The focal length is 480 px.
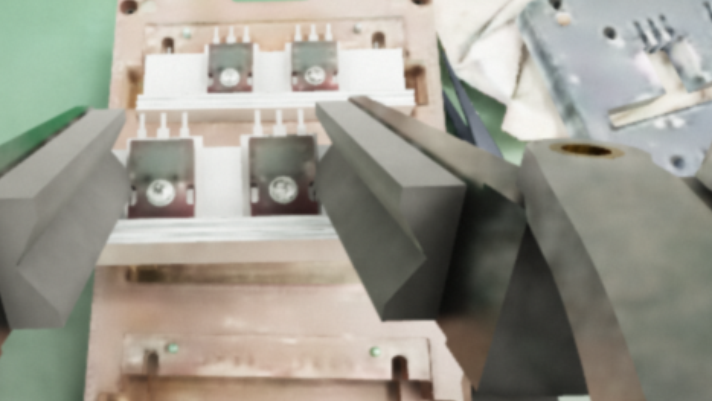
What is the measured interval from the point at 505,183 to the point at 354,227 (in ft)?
0.104

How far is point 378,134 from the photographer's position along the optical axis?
0.086 metres

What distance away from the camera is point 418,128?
0.087 m

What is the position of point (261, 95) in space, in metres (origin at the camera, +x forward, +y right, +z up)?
(0.166, -0.036, 0.034)

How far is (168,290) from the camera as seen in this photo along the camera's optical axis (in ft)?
0.459

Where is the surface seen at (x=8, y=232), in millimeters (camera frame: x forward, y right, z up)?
(49, -43, -4)

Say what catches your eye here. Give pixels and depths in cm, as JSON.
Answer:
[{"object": "black tweezers", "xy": [476, 128], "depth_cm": 21.9}]

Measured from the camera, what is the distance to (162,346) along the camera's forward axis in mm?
134

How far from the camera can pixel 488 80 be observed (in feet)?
0.775

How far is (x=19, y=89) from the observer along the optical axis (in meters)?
0.195

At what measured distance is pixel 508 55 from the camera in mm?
243

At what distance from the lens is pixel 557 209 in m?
0.040
